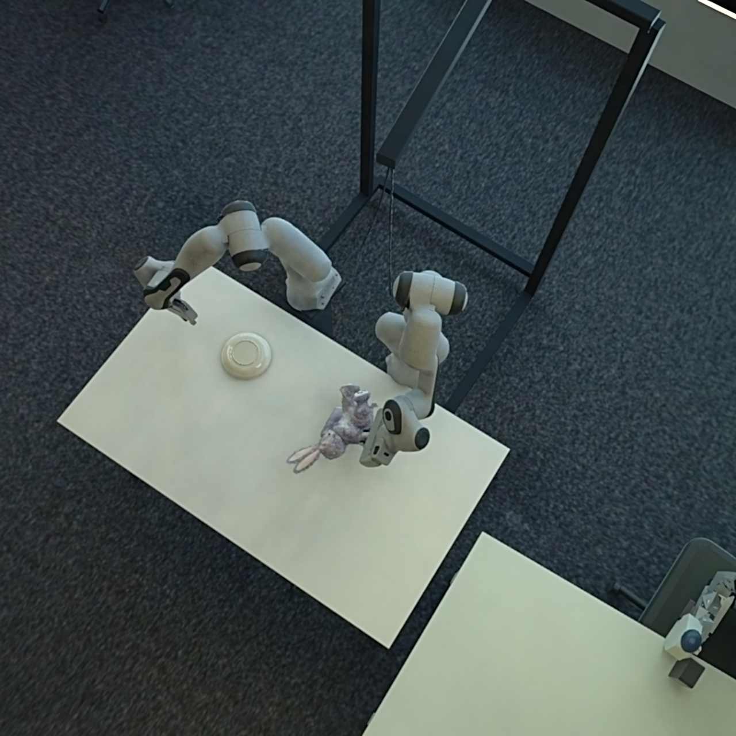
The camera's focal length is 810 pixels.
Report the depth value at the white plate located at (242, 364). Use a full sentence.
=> The scene depth at the white plate located at (242, 364) is 2.9 m.
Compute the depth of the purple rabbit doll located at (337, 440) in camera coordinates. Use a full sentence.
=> The purple rabbit doll located at (337, 440) has a depth from the camera of 2.7 m.
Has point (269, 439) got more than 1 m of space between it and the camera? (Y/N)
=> Y
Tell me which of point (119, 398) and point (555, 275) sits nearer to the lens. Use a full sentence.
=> Of point (555, 275) and point (119, 398), the one nearer the lens is point (119, 398).
